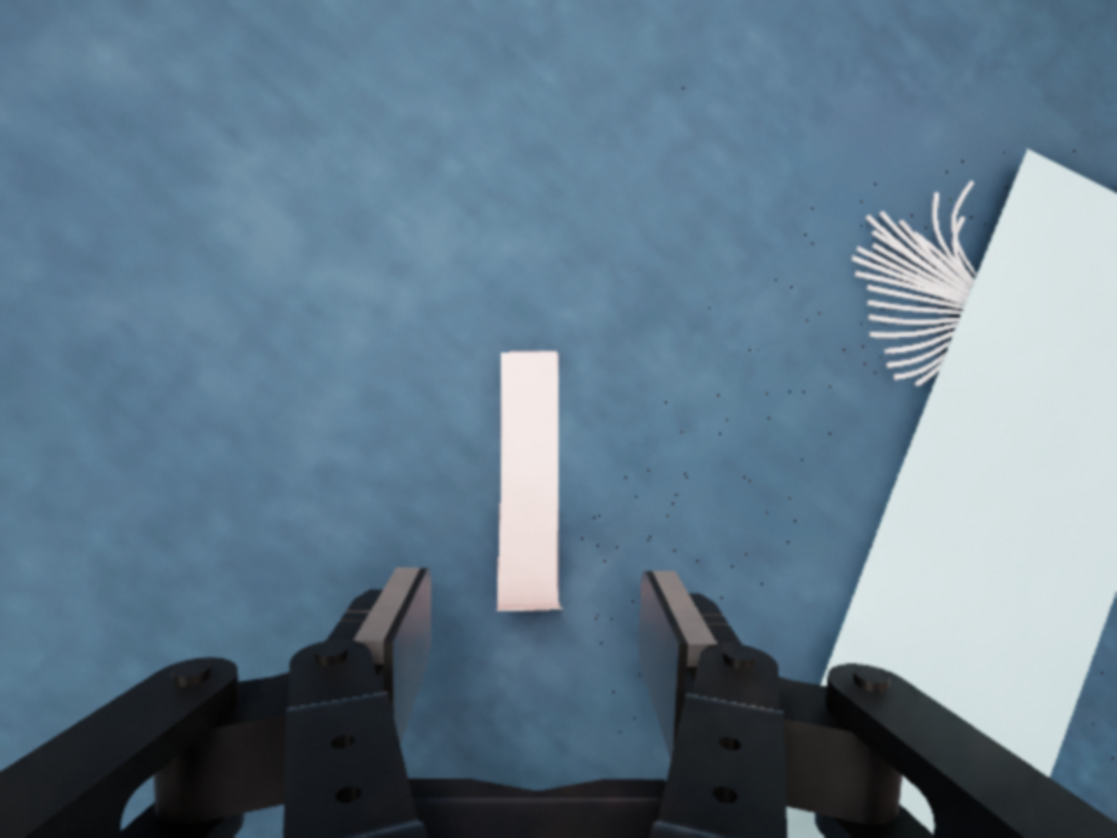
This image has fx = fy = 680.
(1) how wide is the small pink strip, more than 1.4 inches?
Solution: no
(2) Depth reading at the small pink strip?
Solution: 7.0 inches
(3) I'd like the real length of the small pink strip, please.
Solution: 2.6 inches
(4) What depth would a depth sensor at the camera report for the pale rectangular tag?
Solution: 7.2 inches
